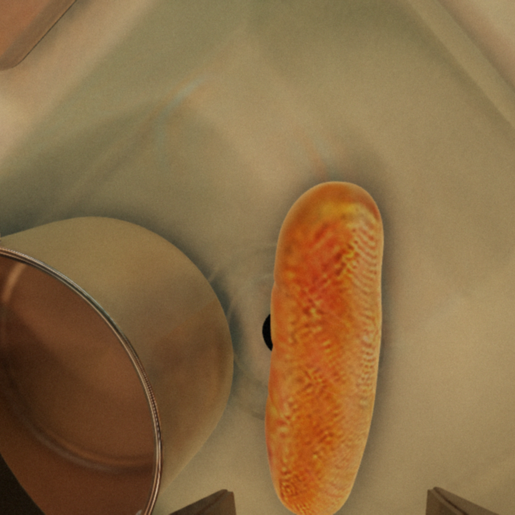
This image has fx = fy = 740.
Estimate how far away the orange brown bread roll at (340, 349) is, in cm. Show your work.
Physical size ≈ 3.1 cm
Endpoints: (272, 346), (379, 351)
Size in the image = √((379 - 272)² + (351 - 346)²) = 107 px
Distance from the camera = focal length × physical size / size in the image = 740 × 3.1 / 107 = 21.4 cm
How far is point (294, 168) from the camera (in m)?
0.226
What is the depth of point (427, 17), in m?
0.191
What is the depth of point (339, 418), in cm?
21.0
